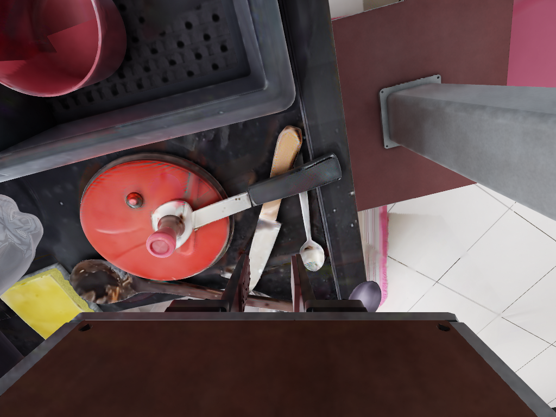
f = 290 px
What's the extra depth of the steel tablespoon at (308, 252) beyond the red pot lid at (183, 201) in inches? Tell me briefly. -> About 3.0 inches.
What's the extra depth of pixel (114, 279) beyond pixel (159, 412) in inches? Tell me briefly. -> About 12.5 inches.
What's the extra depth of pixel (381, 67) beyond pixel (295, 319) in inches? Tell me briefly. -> About 27.8 inches.
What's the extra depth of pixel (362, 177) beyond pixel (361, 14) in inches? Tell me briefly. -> About 7.4 inches.
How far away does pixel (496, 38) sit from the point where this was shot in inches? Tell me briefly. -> About 31.7 inches from the camera.
